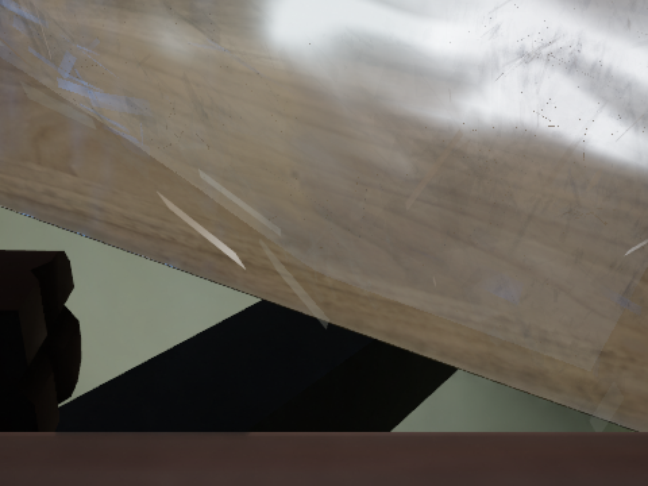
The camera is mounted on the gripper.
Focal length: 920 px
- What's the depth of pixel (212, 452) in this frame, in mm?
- Approximately 55 millimetres
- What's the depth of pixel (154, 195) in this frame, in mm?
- Approximately 453 millimetres
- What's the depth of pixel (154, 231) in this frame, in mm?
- Approximately 460 millimetres
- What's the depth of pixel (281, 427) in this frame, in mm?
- Approximately 796 millimetres
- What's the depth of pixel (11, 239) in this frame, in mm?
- Approximately 1874 millimetres
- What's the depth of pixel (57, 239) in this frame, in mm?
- Approximately 1802 millimetres
